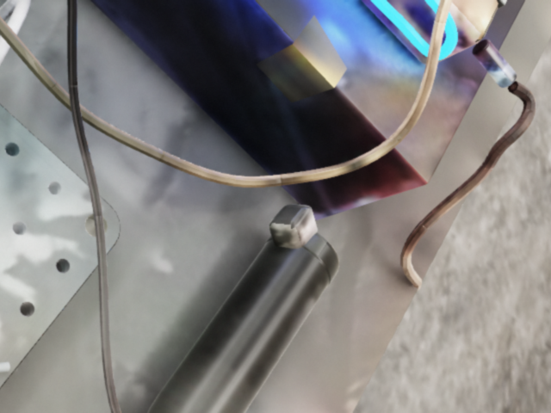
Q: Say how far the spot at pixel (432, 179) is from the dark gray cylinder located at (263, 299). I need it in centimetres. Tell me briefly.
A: Straight line: 18.6 cm.
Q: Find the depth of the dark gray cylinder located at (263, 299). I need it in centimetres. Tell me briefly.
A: About 41.0 cm.
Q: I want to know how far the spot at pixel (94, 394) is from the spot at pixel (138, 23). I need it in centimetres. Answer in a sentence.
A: It comes to 18.4 cm.
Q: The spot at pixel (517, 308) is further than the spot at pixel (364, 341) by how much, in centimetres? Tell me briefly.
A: Close to 129.1 cm.
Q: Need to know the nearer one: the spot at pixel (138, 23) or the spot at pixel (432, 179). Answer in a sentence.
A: The spot at pixel (138, 23) is in front.
